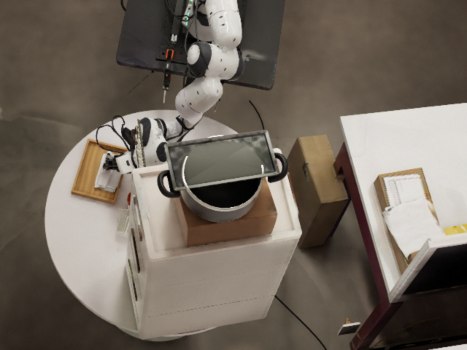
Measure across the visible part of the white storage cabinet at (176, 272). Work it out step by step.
True size ≈ 53.5 cm
Endpoints: (126, 255), (269, 306)
Size in the image = √((269 − 126)² + (306 − 255)²) = 152 px
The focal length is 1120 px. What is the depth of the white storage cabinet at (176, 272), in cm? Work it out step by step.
Depth = focal length × true size ÷ size in the image = 1120 × 53.5 ÷ 152 = 394.2 cm
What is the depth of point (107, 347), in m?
4.753
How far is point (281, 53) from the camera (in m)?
5.452
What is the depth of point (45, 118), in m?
5.166
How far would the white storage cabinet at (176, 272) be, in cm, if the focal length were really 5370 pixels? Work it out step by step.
Depth = focal length × true size ÷ size in the image = 5370 × 53.5 ÷ 152 = 1890.1 cm
